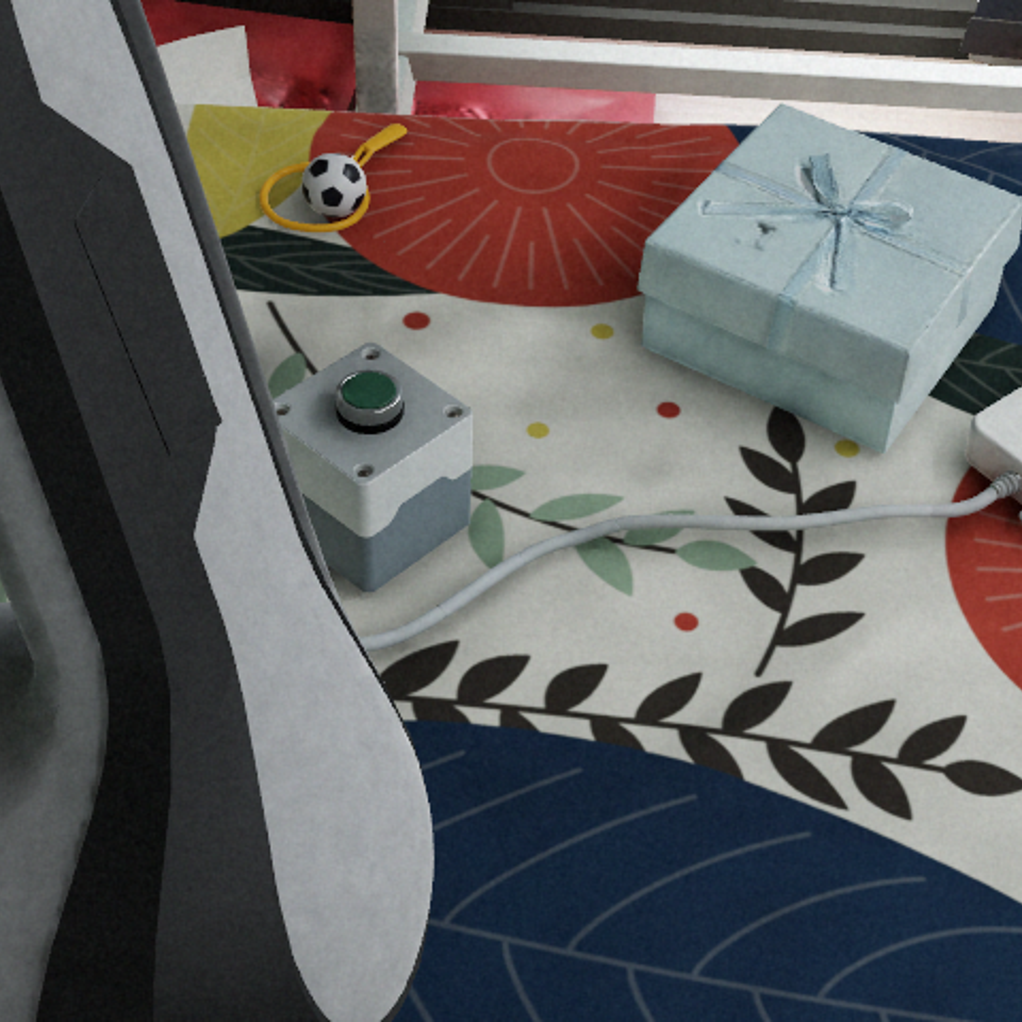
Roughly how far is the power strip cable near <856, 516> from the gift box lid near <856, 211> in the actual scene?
172 mm
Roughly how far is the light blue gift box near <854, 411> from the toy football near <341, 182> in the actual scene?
310 mm
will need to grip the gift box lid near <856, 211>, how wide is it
154 mm
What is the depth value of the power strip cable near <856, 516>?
925 mm
